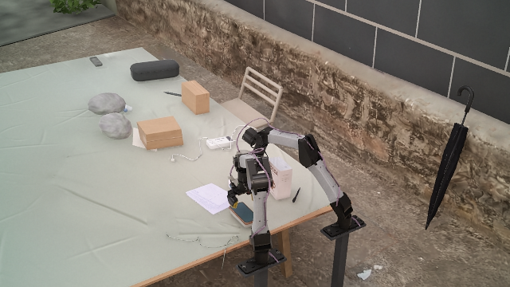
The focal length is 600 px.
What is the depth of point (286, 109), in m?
4.55
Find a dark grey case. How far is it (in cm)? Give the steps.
Location: (148, 68)
Edges: (130, 73), (179, 67)
Size in pixels = sqrt((179 - 130)^2 + (73 - 67)^2) = 49 px
Actual size ≈ 34.2 cm
Depth = focal length * actual size / size in pixels = 600 * 34.2 / 49 = 418.8 cm
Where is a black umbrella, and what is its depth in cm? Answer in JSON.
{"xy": [457, 144], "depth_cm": 320.1}
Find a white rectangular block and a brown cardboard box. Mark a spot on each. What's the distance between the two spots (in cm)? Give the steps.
White rectangular block: pixel (211, 144), depth ≈ 336.4 cm
Brown cardboard box: pixel (156, 130), depth ≈ 331.8 cm
Difference in the image plane ≈ 31.3 cm
Depth difference = 336.4 - 331.8 = 4.6 cm
Distance = sqrt(difference in the image plane^2 + depth difference^2) = sqrt(31.3^2 + 4.6^2) = 31.6 cm
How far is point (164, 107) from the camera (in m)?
3.84
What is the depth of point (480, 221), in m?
3.31
